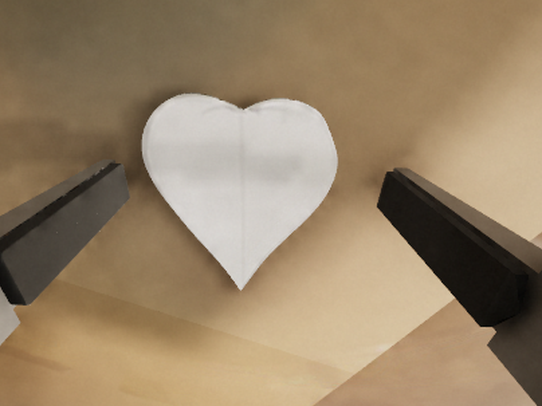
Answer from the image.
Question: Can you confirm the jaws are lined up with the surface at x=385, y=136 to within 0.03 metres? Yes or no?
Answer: no

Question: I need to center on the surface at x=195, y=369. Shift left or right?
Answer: left

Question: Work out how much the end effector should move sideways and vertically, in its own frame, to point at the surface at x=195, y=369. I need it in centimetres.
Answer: 3.2 centimetres to the left, 12.7 centimetres down

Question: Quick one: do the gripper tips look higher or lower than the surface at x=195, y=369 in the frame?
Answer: higher

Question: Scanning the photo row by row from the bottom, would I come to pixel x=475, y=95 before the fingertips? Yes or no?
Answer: no

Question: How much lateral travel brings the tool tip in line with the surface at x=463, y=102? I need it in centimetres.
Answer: 6.2 centimetres to the right

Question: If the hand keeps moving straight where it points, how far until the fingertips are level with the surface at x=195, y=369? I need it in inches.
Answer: 0.5 inches

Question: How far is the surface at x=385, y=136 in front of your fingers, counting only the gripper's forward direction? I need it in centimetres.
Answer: 0.9 centimetres

